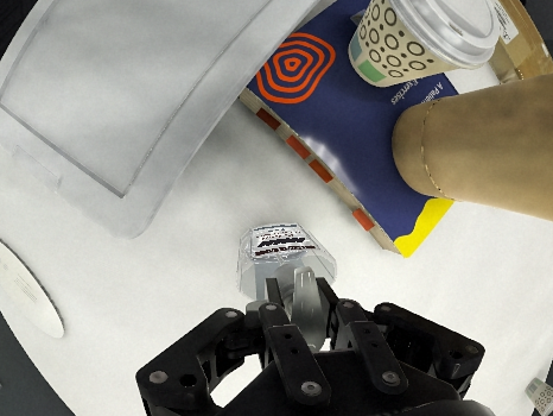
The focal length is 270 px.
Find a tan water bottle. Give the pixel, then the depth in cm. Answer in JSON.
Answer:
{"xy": [532, 124], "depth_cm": 9.5}

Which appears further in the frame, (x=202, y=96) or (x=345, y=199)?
(x=345, y=199)

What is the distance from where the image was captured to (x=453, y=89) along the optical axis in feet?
0.814

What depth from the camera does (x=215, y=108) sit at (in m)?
0.154

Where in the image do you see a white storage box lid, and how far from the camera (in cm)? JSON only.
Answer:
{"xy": [113, 25], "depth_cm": 14.0}

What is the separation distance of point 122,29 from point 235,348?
210mm

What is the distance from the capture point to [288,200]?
289 millimetres

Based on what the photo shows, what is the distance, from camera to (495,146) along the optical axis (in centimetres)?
12.4

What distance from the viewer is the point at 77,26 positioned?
0.135m

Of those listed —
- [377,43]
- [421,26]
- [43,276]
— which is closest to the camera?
[421,26]

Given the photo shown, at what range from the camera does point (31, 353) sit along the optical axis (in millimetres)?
274

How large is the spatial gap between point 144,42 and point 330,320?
0.670ft

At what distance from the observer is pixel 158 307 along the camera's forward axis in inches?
11.36

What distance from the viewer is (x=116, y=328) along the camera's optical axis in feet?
0.938

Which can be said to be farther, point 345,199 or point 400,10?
point 345,199

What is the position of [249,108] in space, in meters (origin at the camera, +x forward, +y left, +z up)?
(0.270, 0.026, 0.102)

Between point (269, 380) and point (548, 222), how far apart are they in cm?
60.4

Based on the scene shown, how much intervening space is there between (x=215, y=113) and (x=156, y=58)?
5.8cm

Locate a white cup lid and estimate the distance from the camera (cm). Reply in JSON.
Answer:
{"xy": [433, 11], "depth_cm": 10.7}

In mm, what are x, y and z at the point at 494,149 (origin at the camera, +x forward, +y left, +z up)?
(125, -128, 38)
